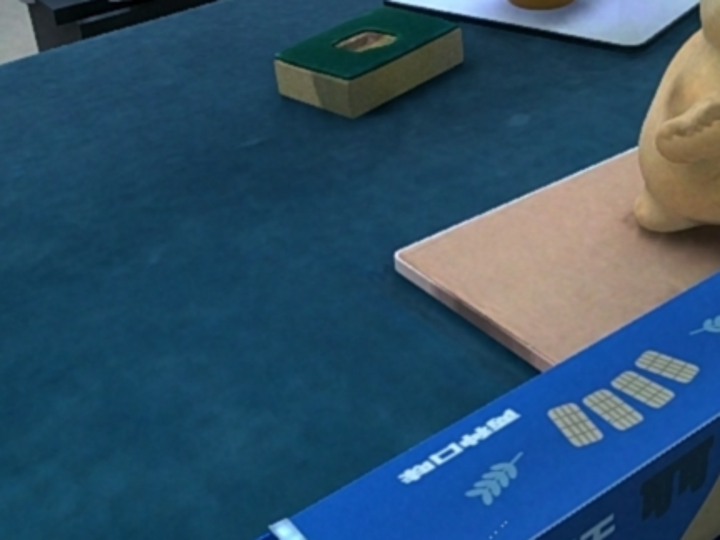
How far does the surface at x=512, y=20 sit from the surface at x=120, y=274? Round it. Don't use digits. thirty-nine centimetres
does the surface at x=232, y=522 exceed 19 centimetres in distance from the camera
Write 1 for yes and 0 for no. 1
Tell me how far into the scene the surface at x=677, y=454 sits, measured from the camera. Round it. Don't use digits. thirty-one centimetres
